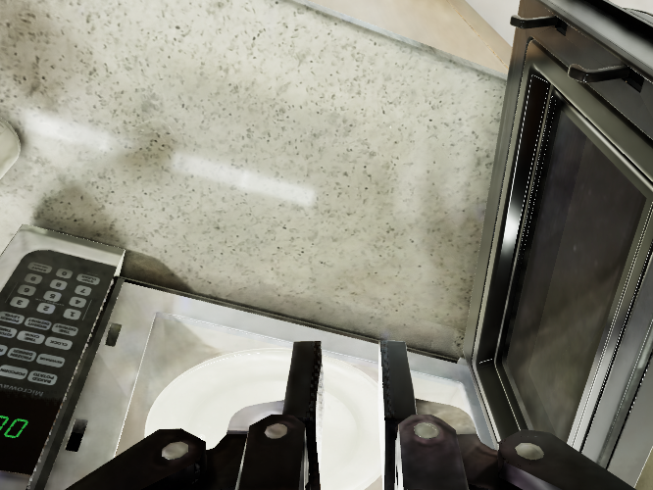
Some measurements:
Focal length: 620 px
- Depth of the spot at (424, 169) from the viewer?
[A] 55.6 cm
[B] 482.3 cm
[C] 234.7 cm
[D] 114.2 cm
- [A]
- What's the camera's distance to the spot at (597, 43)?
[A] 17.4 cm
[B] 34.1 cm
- [B]
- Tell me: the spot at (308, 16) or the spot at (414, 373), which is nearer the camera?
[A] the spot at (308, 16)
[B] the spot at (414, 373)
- [A]
